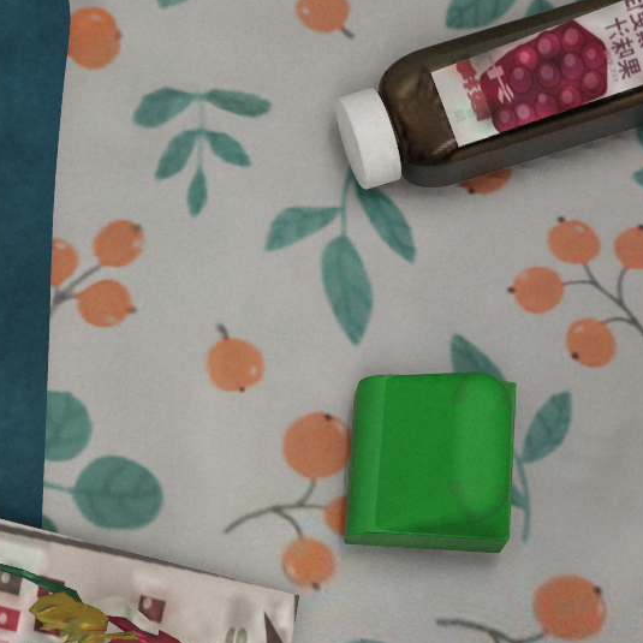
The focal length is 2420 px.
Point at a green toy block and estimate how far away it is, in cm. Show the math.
Location: (460, 496)
Opposite edges: (426, 549), (436, 373)
Size in the image = sqrt((436 - 426)^2 + (549 - 373)^2) = 176 px
Real size: about 7.5 cm
Distance = focal length * real size / size in the image = 2420 * 7.5 / 176 = 103.1 cm
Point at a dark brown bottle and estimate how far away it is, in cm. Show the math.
Location: (620, 70)
Opposite edges: (534, 14), (575, 147)
Size in the image = sqrt((575 - 534)^2 + (147 - 14)^2) = 139 px
Real size: about 6.1 cm
Distance = focal length * real size / size in the image = 2420 * 6.1 / 139 = 106.2 cm
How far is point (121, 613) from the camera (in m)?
0.970
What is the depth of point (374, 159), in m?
1.014
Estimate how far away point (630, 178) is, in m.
1.056
